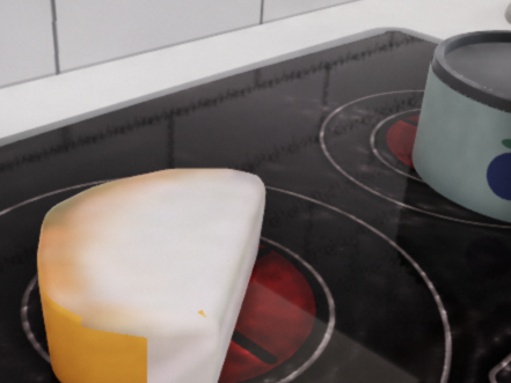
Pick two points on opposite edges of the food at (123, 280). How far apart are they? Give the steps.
Physical size ~ 3.6 cm
Endpoints: (37, 267), (243, 298)
Apparent size = sqrt((243 - 37)**2 + (298 - 267)**2) = 208 px
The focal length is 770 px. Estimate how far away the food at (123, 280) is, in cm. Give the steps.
Depth = focal length * physical size / apparent size = 770 * 3.6 / 208 = 13.3 cm
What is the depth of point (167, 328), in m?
0.12
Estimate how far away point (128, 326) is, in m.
0.12
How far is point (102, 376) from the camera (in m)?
0.13
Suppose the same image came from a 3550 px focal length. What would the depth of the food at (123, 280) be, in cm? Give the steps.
Depth = focal length * physical size / apparent size = 3550 * 3.6 / 208 = 61.4 cm
